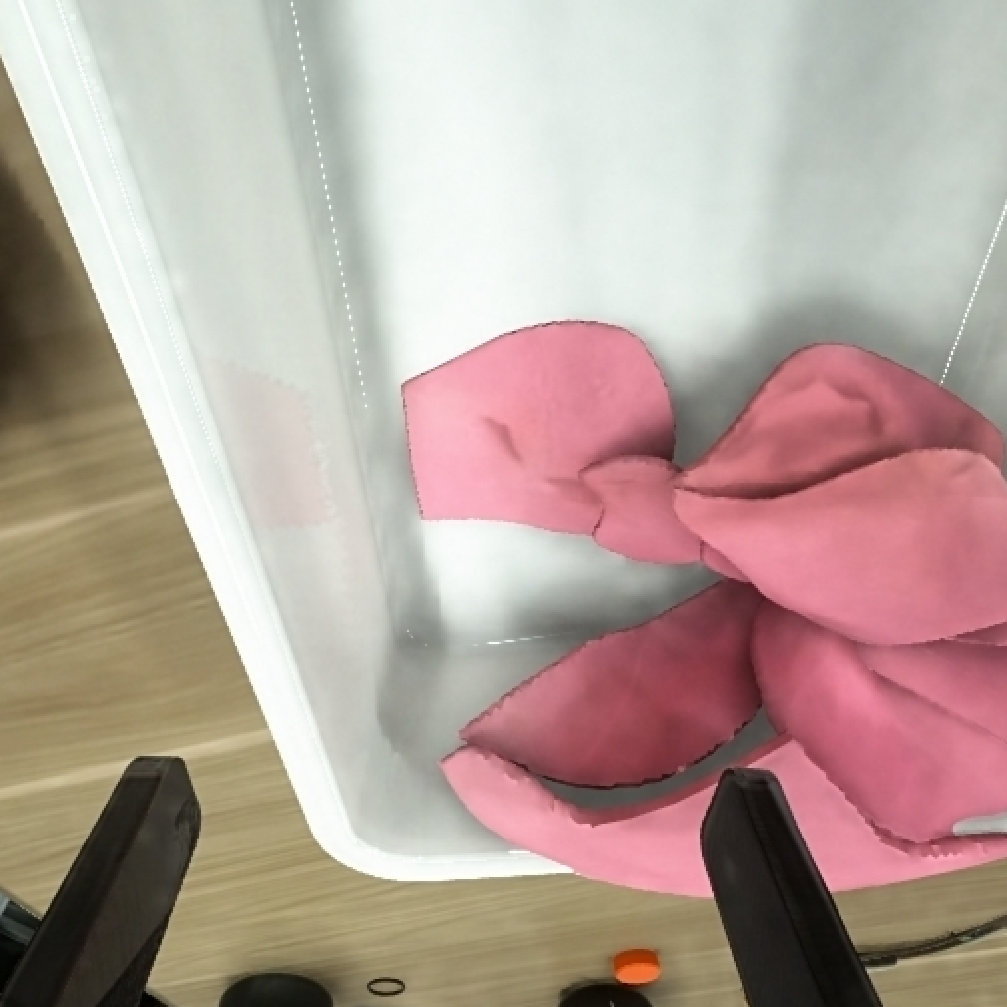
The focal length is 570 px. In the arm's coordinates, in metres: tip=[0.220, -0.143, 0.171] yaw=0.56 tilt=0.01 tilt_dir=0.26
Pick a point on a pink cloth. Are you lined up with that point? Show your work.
Pink cloth: pixel (854, 571)
Where the gripper would land: (450, 425)
Gap right in the picture ≈ 0.124 m
Gap up in the picture ≈ -0.021 m
Picture right, in the arm's axes = (cos(yaw), sin(yaw)) = (cos(0.56), sin(0.56)) = (0.847, 0.531)
Picture up, in the arm's axes = (-sin(yaw), cos(yaw)) = (-0.531, 0.847)
Move = gap right × picture right + gap up × picture up = 0.124 × (0.847, 0.531) + (-0.021) × (-0.531, 0.847) = (0.116, 0.048) m
Goal = tip + move = (0.220, -0.143) + (0.116, 0.048) = (0.336, -0.095) m
Distance to move = √(0.116² + 0.048²) = 0.126 m
Lined up (within 0.02 m)? 0.126 ≥ 0.02, so no
